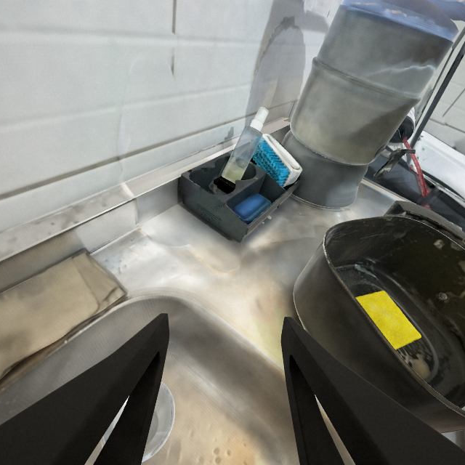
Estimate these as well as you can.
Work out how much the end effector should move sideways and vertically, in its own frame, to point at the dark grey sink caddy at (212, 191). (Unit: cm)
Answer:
The gripper should go 3.7 centimeters left and 4.4 centimeters down.
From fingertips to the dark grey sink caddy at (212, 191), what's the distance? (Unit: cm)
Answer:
41.2 centimeters away.
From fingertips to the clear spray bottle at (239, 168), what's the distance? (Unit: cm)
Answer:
41.1 centimeters away.
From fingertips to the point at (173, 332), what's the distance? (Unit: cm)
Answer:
30.9 centimeters away.
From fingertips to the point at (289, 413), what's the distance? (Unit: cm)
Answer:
29.5 centimeters away.
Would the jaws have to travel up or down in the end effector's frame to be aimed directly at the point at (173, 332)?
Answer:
In gripper coordinates, pointing straight at the point at (173, 332) requires the gripper to move down.
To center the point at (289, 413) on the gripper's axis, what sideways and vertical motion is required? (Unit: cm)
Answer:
Aligning the claw with the point at (289, 413) in the gripper's frame takes 7.6 centimeters right and 26.2 centimeters down.
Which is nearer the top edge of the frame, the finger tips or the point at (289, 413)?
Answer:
The finger tips are closer to the top edge than the point at (289, 413).
